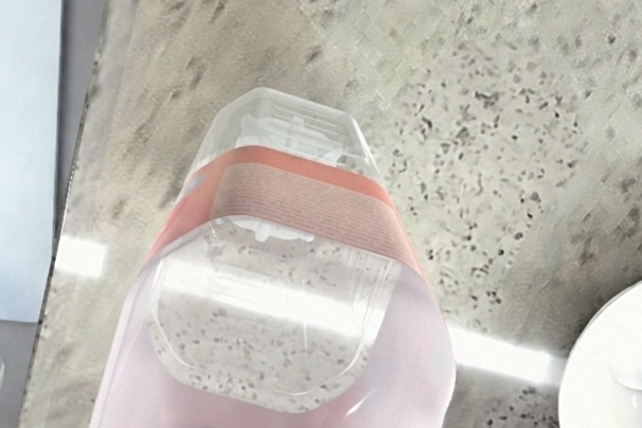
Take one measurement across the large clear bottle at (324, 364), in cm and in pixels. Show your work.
Physical size ≈ 7.5 cm
Edges: (122, 304), (449, 401)
Size in pixels = √((449 − 122)² + (401 − 304)²) = 341 px
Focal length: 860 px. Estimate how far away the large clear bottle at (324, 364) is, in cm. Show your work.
Distance = focal length × physical size / size in pixels = 860 × 7.5 / 341 = 18.9 cm
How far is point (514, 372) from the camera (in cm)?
45.9
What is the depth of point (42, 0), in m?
0.544
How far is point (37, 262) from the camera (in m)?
0.592
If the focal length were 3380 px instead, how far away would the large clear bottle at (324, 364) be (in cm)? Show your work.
Distance = focal length × physical size / size in pixels = 3380 × 7.5 / 341 = 74.3 cm
